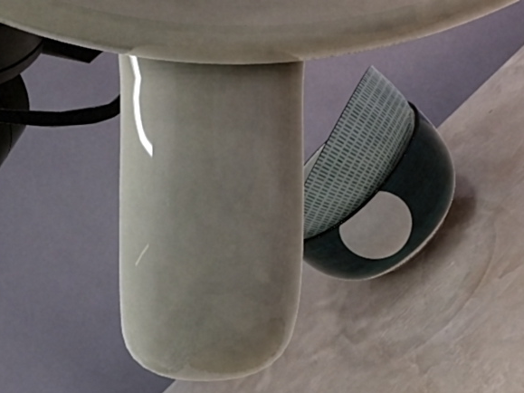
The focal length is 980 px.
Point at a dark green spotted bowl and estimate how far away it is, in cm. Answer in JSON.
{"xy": [392, 215], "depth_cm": 54.1}
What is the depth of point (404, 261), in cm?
57.1
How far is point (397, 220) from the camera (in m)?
0.543
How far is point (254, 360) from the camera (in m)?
0.093
